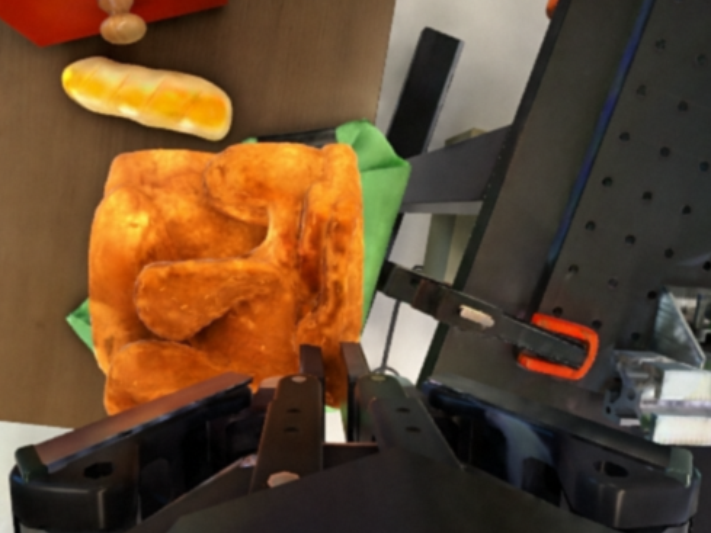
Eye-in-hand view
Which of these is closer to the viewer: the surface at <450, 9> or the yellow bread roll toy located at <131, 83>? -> That's the yellow bread roll toy located at <131, 83>.
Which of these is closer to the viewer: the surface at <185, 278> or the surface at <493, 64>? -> That's the surface at <185, 278>.
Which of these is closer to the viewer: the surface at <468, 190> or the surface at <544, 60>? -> That's the surface at <544, 60>.
